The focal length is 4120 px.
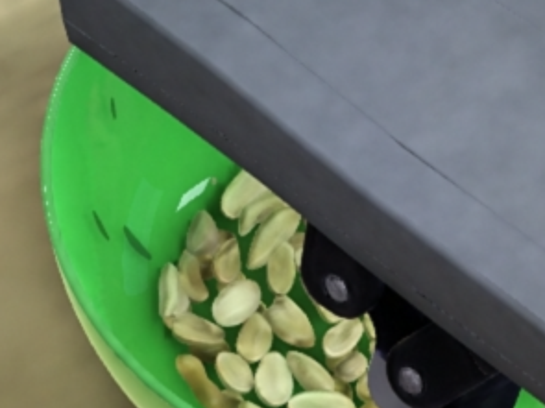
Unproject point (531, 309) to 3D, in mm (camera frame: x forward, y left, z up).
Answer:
(492, -31, -13)

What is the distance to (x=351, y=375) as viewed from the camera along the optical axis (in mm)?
994

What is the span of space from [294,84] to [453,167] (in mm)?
23

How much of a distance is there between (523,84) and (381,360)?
166 mm

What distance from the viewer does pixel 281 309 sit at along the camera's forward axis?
99.8 centimetres

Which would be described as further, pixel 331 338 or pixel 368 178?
pixel 331 338

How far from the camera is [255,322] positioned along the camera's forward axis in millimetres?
996

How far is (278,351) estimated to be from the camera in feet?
3.284

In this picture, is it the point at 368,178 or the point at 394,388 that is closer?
the point at 368,178

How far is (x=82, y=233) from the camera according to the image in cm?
97.9

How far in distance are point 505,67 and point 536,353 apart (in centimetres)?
3.8

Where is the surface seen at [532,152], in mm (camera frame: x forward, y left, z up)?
(505, -32, 6)

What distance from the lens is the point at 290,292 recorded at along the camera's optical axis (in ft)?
3.314

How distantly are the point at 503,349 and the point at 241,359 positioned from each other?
48.8 centimetres

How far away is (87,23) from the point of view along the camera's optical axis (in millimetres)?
534

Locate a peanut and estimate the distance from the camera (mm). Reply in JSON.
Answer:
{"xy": [172, 283], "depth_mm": 996}

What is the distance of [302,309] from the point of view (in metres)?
1.008

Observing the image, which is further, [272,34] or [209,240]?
[209,240]
